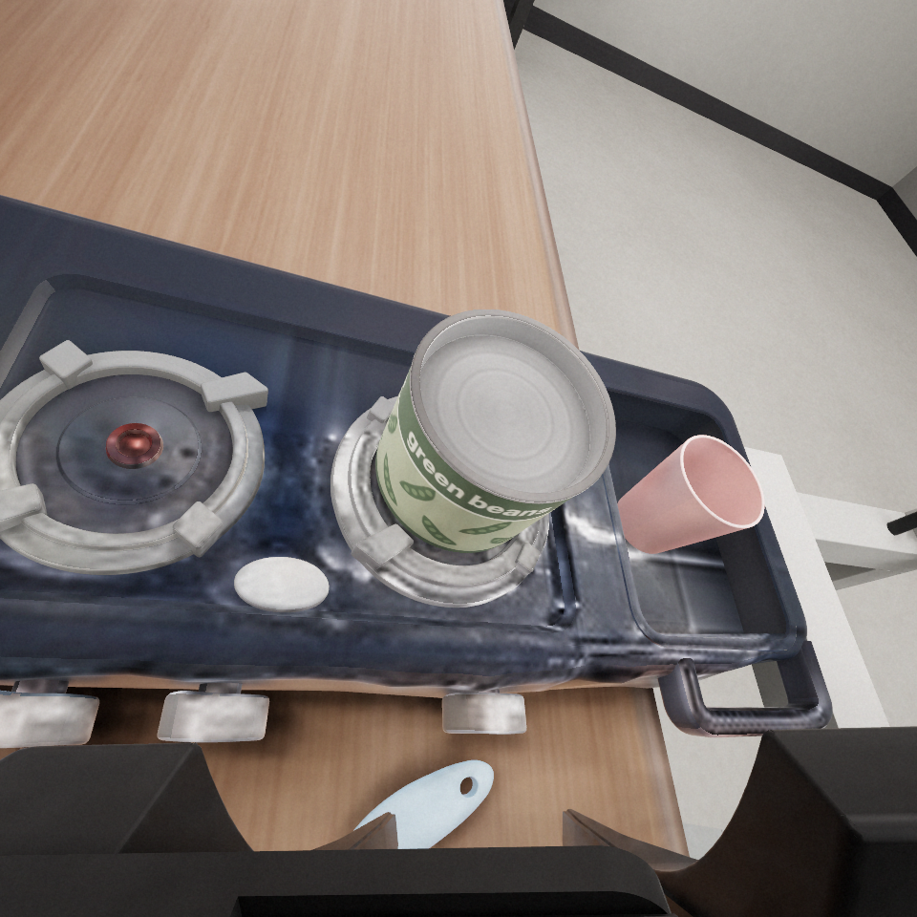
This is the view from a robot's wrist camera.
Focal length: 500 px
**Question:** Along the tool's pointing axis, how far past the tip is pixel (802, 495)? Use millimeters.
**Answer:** 283 millimeters or so.

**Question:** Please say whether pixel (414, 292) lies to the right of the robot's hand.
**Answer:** no

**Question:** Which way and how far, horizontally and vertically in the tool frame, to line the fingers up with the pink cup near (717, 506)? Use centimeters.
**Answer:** It's 11.6 centimeters right and 5.1 centimeters up in the gripper's frame.

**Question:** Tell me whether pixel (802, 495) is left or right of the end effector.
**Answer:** For pixel (802, 495), it's right.

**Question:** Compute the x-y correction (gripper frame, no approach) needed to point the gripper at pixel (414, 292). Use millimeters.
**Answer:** In the gripper frame, pointing the fingers straight at pixel (414, 292) calls for a shift of 33 millimeters left and 153 millimeters up.

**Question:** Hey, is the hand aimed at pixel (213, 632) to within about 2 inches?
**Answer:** no

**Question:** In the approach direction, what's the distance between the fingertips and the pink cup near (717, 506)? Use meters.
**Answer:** The pink cup near (717, 506) is 0.117 meters ahead.

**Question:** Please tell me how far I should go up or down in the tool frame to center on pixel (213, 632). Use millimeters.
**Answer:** The gripper's vertical error to pixel (213, 632), expressed in its own frame, is 49 millimeters up.

